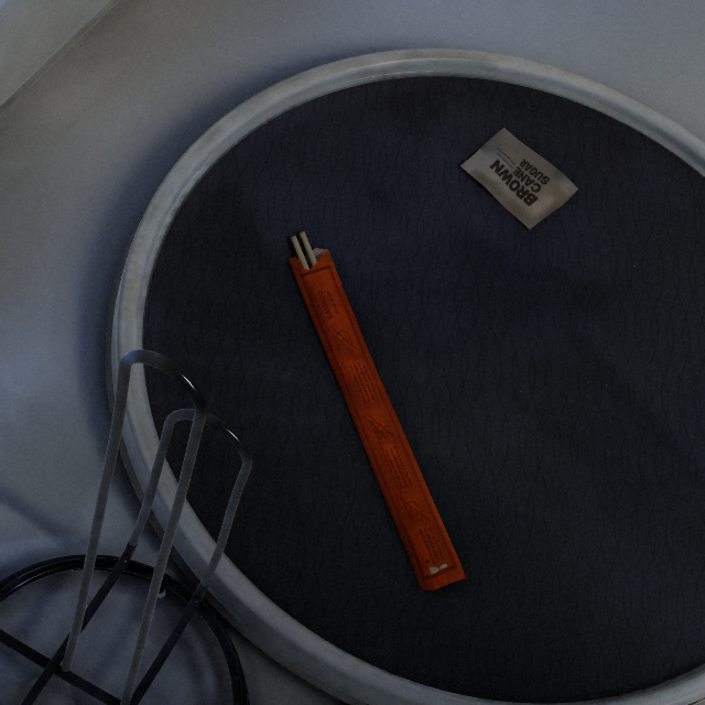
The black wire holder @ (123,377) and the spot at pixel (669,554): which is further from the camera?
The spot at pixel (669,554) is further away.
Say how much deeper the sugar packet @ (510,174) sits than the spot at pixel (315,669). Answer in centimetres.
Estimated 19.3 cm.
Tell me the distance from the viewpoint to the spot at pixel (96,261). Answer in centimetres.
115.6 cm or so.
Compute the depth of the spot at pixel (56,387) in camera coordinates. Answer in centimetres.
Estimated at 110.8 cm.
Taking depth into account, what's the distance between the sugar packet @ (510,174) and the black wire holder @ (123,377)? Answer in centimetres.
About 53.3 cm apart.
